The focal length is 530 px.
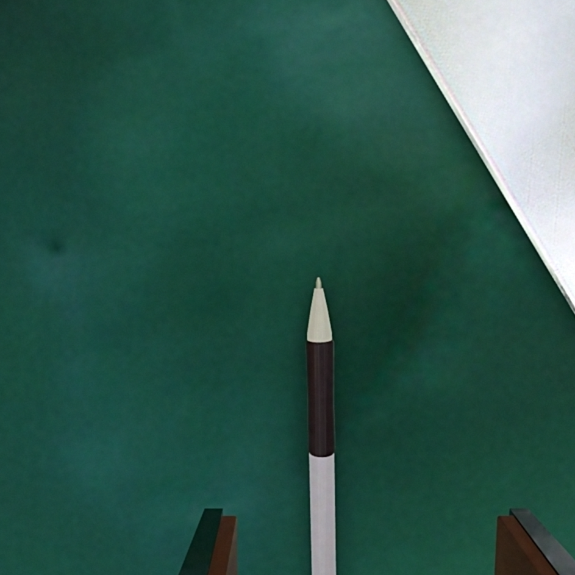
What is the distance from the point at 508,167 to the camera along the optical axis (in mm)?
164

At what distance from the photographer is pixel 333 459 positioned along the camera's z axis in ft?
0.58

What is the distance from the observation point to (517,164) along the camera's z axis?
16.4 cm

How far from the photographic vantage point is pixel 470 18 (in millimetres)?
159

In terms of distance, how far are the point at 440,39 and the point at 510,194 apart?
52 mm

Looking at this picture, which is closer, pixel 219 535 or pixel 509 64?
pixel 219 535

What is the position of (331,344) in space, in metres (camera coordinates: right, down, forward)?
(0.014, 0.018, 0.169)

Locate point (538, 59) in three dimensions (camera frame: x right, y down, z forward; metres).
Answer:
(0.076, -0.069, 0.160)

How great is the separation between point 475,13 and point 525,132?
0.126 feet

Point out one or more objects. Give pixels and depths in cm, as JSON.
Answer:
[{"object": "white pen", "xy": [325, 506], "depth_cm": 17.5}]

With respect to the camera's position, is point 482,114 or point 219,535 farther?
point 482,114

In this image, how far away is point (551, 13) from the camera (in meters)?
0.16

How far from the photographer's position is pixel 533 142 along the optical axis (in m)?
0.16

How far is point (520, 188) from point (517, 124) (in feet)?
0.06

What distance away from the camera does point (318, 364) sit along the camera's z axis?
169mm

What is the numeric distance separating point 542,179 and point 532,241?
19mm

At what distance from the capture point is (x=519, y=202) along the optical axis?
16.5 cm
